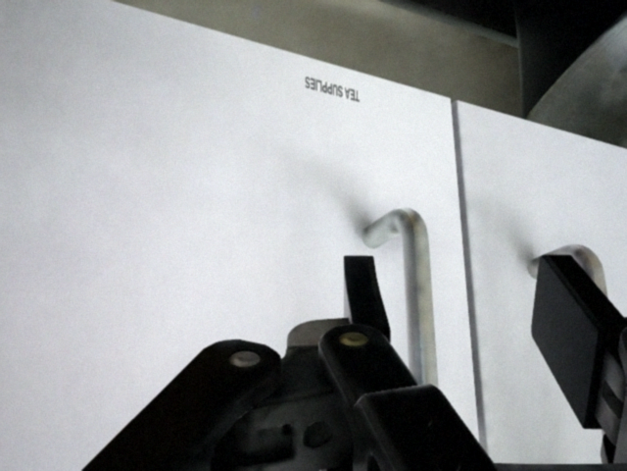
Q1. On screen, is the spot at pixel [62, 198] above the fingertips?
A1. yes

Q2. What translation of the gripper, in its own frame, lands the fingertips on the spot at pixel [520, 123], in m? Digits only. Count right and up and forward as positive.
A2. (+0.067, +0.001, +0.186)

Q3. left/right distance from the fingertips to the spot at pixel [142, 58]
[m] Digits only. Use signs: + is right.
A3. -0.095

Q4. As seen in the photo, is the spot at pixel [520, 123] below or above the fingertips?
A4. above

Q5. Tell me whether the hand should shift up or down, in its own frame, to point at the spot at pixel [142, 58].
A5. up

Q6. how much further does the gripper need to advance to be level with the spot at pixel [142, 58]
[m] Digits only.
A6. 0.114

